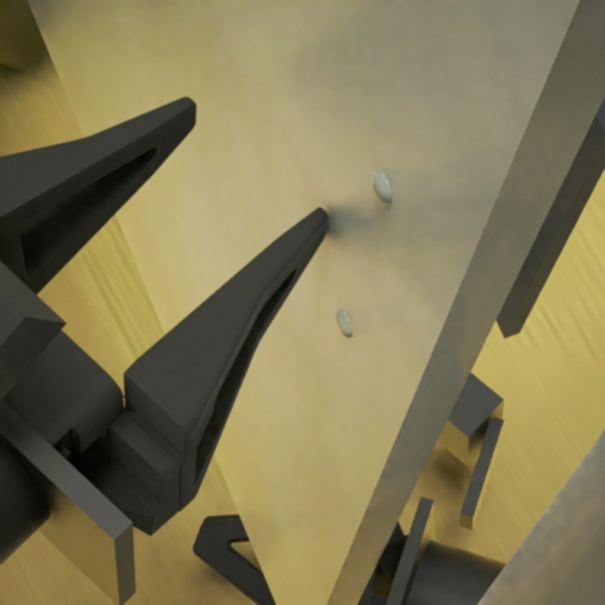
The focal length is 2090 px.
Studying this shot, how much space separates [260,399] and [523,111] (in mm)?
370

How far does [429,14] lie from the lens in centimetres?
39.1

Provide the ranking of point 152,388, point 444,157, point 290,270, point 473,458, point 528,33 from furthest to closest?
point 473,458 > point 290,270 > point 152,388 > point 444,157 > point 528,33

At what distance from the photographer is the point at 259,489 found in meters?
0.79

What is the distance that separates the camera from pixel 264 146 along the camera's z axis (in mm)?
571

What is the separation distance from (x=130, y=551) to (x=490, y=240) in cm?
12.9

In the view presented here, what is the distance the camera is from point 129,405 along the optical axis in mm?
494

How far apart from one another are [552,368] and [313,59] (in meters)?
0.57

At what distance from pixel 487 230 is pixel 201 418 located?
10.3 cm

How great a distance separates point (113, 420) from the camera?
49.4 centimetres

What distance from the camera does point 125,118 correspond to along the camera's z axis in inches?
31.10

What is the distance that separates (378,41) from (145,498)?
0.476 feet

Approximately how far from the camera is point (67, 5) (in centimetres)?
83.0

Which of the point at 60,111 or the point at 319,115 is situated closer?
the point at 319,115

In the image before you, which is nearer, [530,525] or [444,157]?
[444,157]

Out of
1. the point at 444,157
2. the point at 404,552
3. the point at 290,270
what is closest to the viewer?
the point at 444,157

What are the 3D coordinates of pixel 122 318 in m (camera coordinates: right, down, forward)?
(-0.089, 0.008, 1.033)

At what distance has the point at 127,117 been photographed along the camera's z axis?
78.5 centimetres

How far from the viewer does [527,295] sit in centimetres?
54.3

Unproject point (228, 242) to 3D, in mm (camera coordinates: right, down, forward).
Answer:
(-24, -19, 674)

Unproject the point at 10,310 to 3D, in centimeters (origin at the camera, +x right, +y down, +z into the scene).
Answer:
(-5.7, 0.2, 40.9)

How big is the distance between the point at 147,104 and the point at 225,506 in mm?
321

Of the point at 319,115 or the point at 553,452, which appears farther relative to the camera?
the point at 553,452
